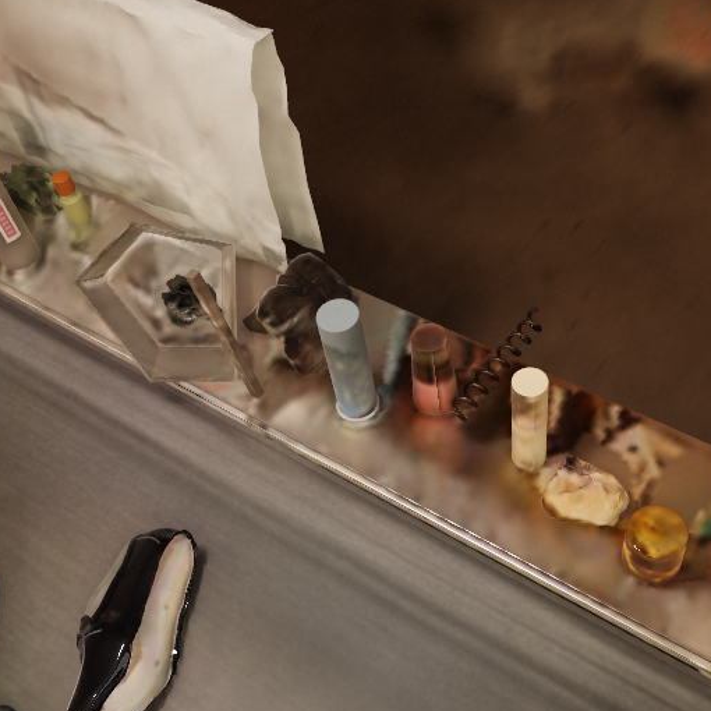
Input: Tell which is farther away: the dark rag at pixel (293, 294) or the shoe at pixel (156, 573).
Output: the dark rag
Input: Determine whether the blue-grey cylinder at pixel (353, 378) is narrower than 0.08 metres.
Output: yes
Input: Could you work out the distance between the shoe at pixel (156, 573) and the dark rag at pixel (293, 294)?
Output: approximately 0.40 metres
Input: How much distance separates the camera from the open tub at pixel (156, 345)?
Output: approximately 1.33 metres
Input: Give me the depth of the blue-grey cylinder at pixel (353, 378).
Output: approximately 1.15 metres
